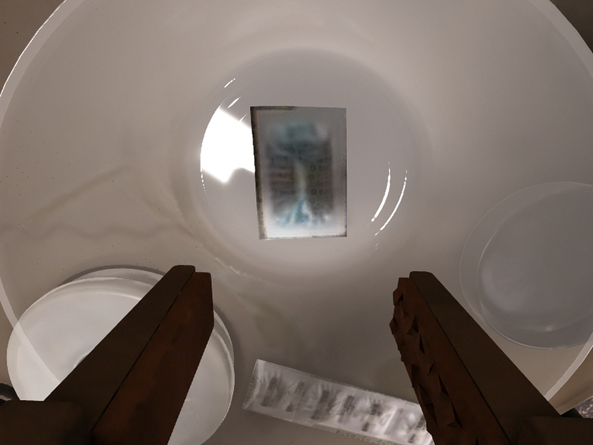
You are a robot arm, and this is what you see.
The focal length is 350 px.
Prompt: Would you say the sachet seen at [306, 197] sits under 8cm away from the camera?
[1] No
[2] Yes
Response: [1] No

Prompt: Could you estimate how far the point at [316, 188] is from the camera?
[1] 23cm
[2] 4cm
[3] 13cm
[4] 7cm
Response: [3] 13cm

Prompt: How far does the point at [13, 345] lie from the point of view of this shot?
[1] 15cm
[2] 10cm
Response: [1] 15cm

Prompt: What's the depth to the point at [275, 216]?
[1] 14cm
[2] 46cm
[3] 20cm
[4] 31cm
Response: [1] 14cm

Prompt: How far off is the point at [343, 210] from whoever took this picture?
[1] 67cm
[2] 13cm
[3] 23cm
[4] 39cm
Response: [2] 13cm

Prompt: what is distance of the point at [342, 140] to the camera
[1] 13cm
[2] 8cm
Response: [1] 13cm

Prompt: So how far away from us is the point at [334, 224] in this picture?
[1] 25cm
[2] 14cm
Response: [2] 14cm

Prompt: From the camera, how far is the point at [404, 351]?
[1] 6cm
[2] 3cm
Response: [1] 6cm

